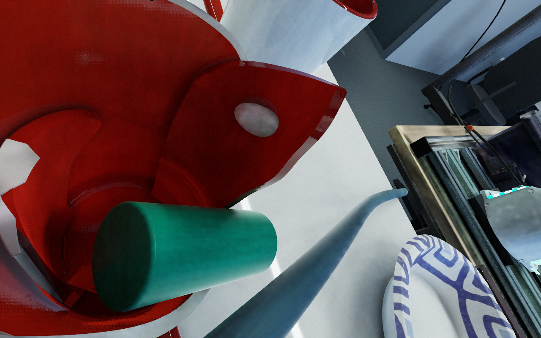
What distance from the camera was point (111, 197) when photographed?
13.8 cm

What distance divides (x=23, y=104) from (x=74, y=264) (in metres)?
0.066

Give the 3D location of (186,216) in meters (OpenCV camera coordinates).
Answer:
(-0.025, 0.014, 0.079)

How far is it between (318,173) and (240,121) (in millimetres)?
160

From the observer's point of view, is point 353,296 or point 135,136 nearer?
point 135,136

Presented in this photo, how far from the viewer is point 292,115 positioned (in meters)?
0.078

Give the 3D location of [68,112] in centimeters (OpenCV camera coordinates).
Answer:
(-6.2, -1.8, 8.2)

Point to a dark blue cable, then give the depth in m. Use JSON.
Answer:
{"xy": [247, 321], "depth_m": 0.038}

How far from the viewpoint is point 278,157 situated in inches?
3.49

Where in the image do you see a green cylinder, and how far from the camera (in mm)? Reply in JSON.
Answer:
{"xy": [169, 241], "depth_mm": 69}

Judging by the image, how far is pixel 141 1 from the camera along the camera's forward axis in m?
0.071

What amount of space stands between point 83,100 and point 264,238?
0.079 meters

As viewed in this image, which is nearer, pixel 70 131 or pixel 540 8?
pixel 70 131

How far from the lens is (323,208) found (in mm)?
225

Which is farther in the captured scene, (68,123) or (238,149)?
(238,149)

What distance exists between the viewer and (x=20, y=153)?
0.065 m

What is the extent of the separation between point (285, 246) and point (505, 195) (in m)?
0.630

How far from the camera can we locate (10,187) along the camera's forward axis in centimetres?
6.1

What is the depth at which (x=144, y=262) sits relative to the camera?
2.54 inches
